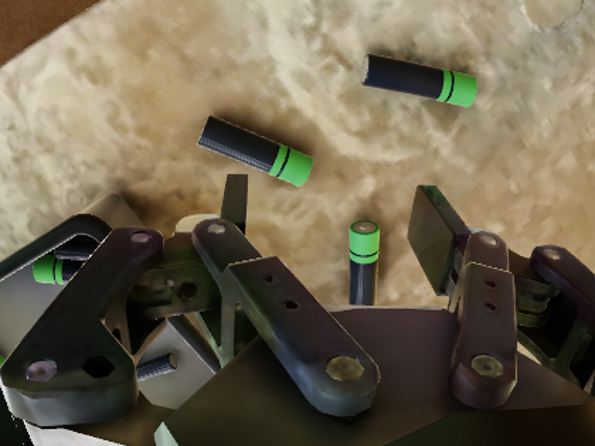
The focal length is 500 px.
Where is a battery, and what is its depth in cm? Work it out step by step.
Pixel: (254, 150)
Endpoints: (202, 129), (310, 173)
Size in pixels = sqrt((310 - 202)^2 + (173 - 129)^2) = 117 px
True size: about 4.9 cm
Depth = focal length * true size / size in pixels = 500 * 4.9 / 117 = 20.9 cm
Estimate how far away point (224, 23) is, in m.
0.20
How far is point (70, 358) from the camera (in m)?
0.08
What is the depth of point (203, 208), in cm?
23.8
